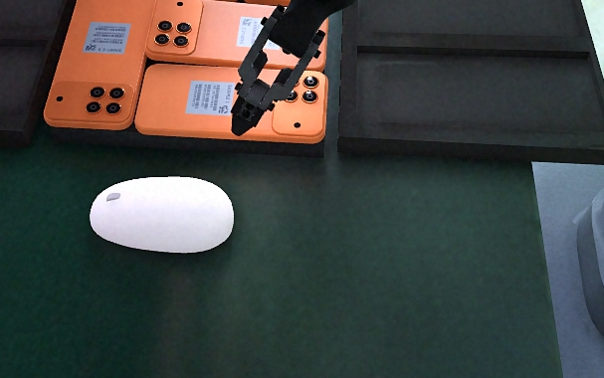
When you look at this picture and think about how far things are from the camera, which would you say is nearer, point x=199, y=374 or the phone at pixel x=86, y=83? Looks like point x=199, y=374.
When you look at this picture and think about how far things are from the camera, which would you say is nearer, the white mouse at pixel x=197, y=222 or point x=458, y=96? Looks like the white mouse at pixel x=197, y=222.
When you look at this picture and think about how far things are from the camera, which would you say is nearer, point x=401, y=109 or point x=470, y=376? Looks like point x=470, y=376.
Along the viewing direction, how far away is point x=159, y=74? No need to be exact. I'd say 31 inches.
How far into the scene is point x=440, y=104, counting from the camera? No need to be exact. Depth: 32 inches.
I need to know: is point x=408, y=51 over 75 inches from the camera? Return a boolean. False
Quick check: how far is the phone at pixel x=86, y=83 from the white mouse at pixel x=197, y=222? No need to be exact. I'd say 7 inches.
